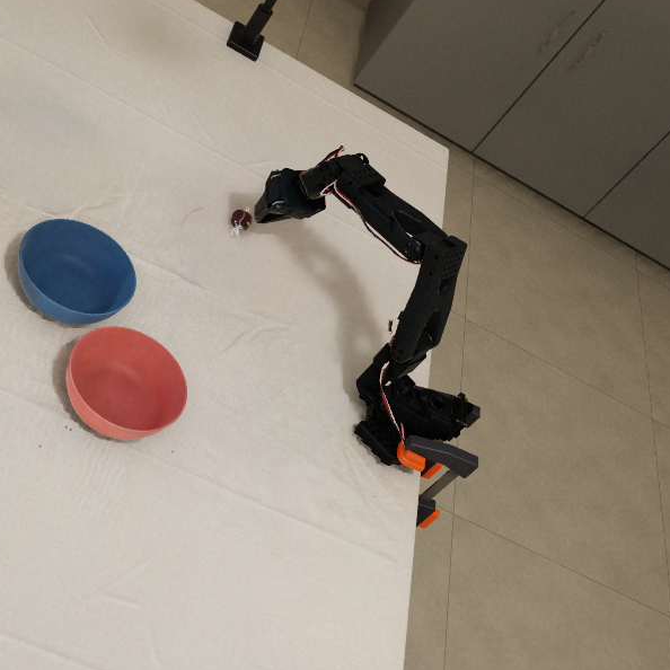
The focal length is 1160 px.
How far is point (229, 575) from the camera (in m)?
1.14
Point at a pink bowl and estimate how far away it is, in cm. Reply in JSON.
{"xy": [132, 387], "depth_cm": 121.0}
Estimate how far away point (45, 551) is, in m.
1.05
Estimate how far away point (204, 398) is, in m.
1.26
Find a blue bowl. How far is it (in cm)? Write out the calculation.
Pixel: (55, 250)
Edge pixels: (18, 271), (135, 271)
Span in pixels = 135 − 18 = 117 px
True span ≈ 13.0 cm
Depth = focal length × true span ÷ span in pixels = 1160 × 13.0 ÷ 117 = 128.9 cm
